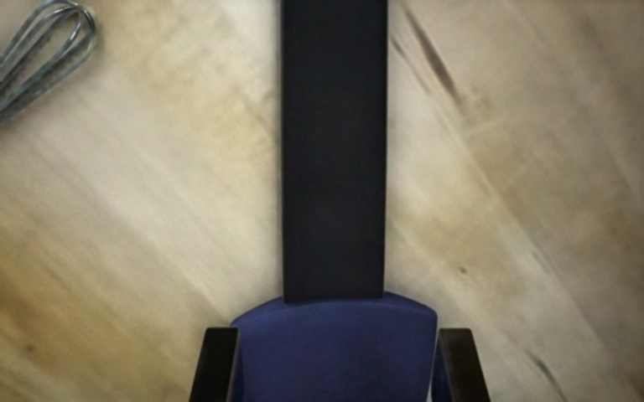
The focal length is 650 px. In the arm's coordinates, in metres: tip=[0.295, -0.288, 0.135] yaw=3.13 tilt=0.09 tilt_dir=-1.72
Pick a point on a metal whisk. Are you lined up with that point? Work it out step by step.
Metal whisk: at (71, 4)
Spot straight below the gripper: (331, 235)
Offset right in the picture ≈ -0.067 m
Offset up in the picture ≈ 0.068 m
Picture right, in the arm's axes = (cos(yaw), sin(yaw)) = (cos(3.13), sin(3.13)) = (-1.000, 0.012)
Picture up, in the arm's axes = (-sin(yaw), cos(yaw)) = (-0.012, -1.000)
Move = offset right × picture right + offset up × picture up = -0.067 × (-1.000, 0.012) + 0.068 × (-0.012, -1.000) = (0.066, -0.069) m
New position = tip + move = (0.295, -0.288) + (0.066, -0.069) = (0.361, -0.357) m
Length of the move = √(0.066² + (-0.069)²) = 0.095 m
Lined up (within 0.02 m)? 0.095 ≥ 0.02, so no
